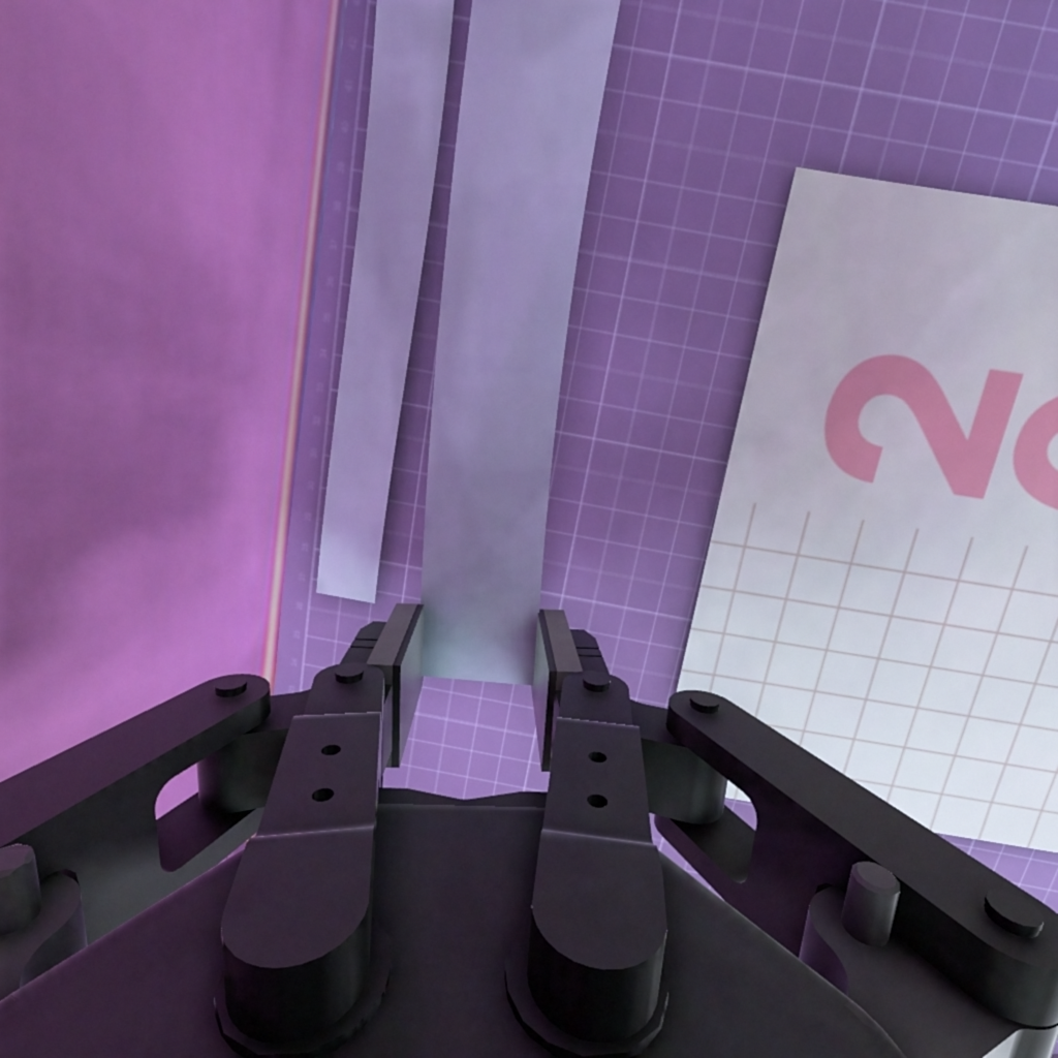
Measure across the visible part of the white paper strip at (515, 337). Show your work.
True size ~ 2.9 cm
Endpoints: (438, 328), (565, 343)
Size in pixels = sqrt((565 - 438)**2 + (343 - 328)**2) = 128 px
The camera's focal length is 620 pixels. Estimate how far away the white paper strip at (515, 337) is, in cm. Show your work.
Depth = focal length * true size / size in pixels = 620 * 2.9 / 128 = 14.0 cm
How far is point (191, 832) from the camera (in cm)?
9.8
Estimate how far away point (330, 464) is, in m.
0.186
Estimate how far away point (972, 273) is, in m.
0.167
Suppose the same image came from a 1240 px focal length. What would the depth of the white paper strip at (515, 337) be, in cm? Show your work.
Depth = focal length * true size / size in pixels = 1240 * 2.9 / 128 = 28.1 cm
